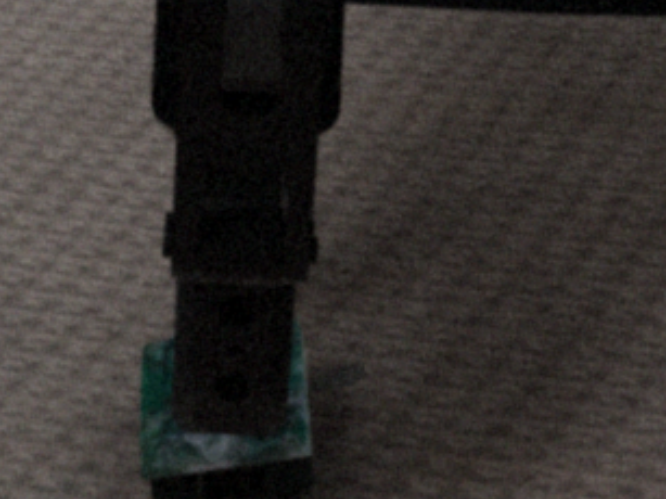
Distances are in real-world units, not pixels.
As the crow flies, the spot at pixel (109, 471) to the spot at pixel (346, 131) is 15.1 cm.
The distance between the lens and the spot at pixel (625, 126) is 68.8 cm.
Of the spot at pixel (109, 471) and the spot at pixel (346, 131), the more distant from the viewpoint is the spot at pixel (346, 131).
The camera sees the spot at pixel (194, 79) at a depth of 47.2 cm.
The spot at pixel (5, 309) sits 65.5 cm from the camera.
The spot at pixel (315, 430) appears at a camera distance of 58.9 cm.
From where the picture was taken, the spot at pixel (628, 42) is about 72.9 cm away.
